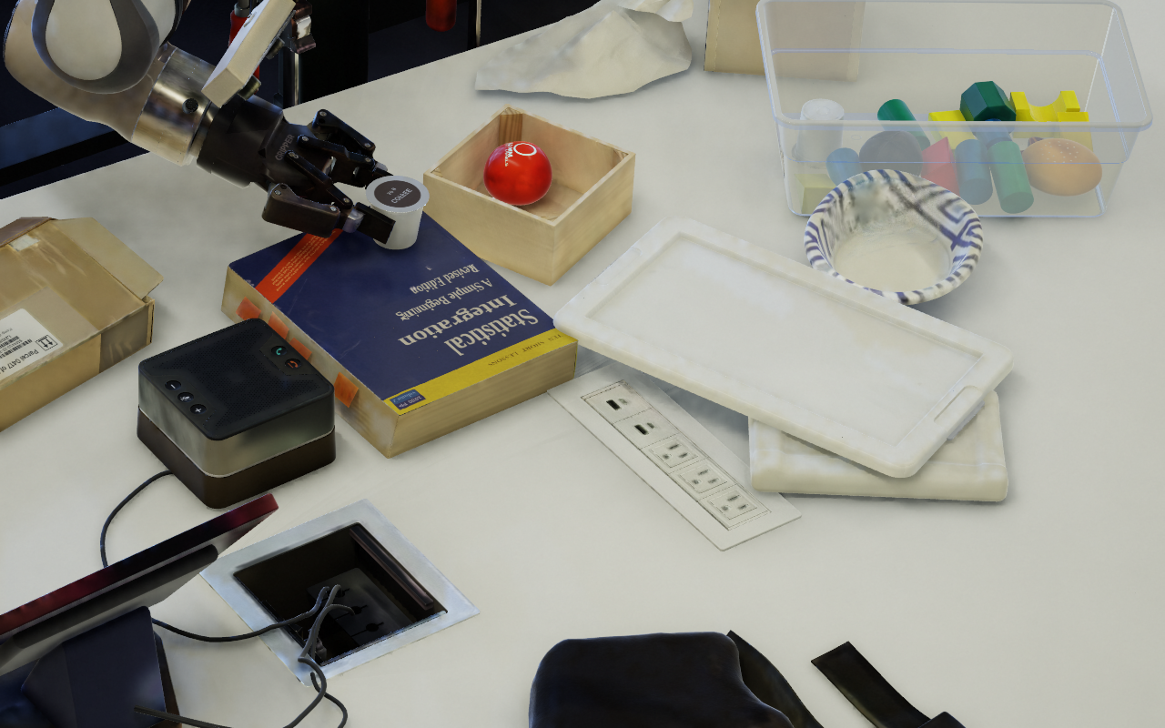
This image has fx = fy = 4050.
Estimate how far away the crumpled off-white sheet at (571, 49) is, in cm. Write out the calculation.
True size ~ 17.0 cm
Edges: (505, 49), (691, 49)
Size in the image = 691 - 505 = 186 px
Depth = focal length * true size / size in the image = 4050 * 17.0 / 186 = 370.2 cm
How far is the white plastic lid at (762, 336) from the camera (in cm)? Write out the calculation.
True size ~ 33.9 cm
Edges: (602, 271), (970, 420)
Size in the image = sqrt((970 - 602)**2 + (420 - 271)**2) = 397 px
Depth = focal length * true size / size in the image = 4050 * 33.9 / 397 = 345.8 cm
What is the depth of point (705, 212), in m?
3.518
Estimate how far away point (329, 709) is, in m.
2.997
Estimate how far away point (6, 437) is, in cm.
322.9
